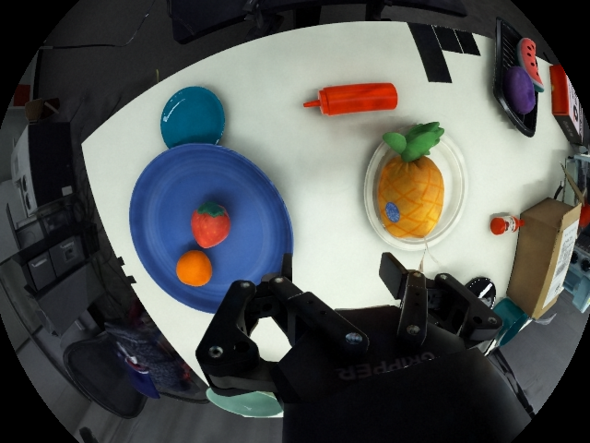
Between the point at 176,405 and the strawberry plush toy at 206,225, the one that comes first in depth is the strawberry plush toy at 206,225.
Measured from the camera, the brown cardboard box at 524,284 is 10.5 in away.
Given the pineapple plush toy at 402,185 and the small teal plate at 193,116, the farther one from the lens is the small teal plate.
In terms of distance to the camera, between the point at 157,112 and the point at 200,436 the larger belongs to the point at 200,436.
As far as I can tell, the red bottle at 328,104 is 8.2 in from the camera.
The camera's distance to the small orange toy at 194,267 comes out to 10.2 in.
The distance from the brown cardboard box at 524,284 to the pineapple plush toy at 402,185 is 18.0 in.
